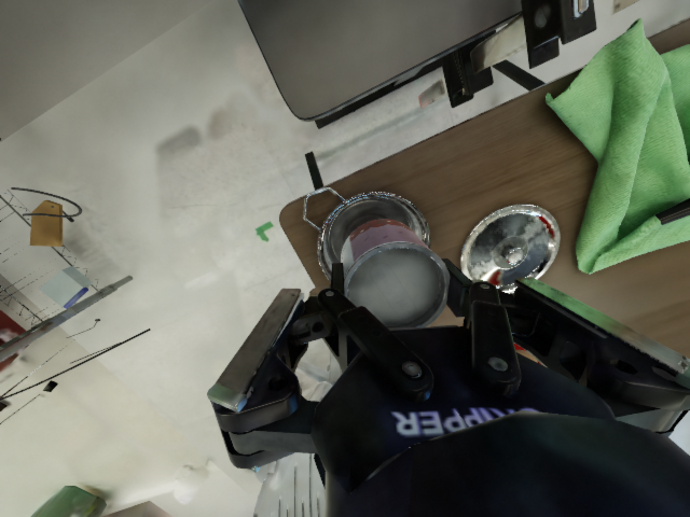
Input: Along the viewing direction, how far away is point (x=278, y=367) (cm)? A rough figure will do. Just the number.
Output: 8
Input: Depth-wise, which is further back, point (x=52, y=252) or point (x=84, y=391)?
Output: point (x=84, y=391)
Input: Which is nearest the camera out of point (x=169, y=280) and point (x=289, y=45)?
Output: point (x=289, y=45)
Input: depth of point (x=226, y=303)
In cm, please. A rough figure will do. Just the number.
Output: 109
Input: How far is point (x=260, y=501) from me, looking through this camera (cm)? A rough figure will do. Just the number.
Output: 55
